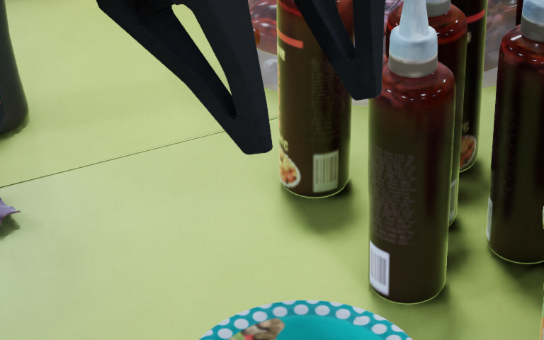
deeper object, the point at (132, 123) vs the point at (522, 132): the point at (132, 123)
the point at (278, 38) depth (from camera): 949 mm
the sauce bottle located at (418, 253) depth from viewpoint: 878 mm
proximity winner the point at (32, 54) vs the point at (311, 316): the point at (311, 316)
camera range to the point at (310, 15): 546 mm
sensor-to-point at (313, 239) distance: 962 mm
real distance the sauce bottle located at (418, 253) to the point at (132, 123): 300 mm
